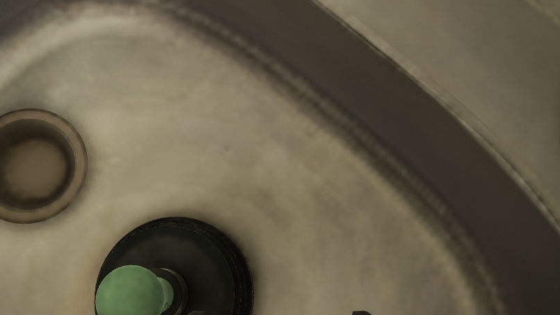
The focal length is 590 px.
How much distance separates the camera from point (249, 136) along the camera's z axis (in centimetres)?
37.3

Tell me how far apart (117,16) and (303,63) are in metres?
0.129

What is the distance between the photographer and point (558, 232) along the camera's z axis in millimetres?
264

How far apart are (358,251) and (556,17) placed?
16.8 cm

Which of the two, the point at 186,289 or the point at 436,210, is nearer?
the point at 186,289

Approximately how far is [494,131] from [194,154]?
0.185 metres

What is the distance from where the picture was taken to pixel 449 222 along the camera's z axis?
0.349 metres

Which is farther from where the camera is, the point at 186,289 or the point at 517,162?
the point at 186,289

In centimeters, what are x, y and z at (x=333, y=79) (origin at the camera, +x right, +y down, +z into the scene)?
(3.1, -4.5, 33.9)

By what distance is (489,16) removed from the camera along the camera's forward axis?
284 mm

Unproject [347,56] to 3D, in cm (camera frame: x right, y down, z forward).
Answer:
(3.5, -5.2, 30.6)

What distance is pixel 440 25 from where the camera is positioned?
0.282 metres

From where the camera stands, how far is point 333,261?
35.9cm

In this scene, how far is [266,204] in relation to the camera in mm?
367

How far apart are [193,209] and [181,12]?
0.413ft

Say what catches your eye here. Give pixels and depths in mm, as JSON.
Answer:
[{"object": "drain strainer", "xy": [27, 176], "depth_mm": 364}]

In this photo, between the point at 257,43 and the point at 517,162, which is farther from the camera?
the point at 257,43

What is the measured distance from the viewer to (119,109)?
14.82 inches
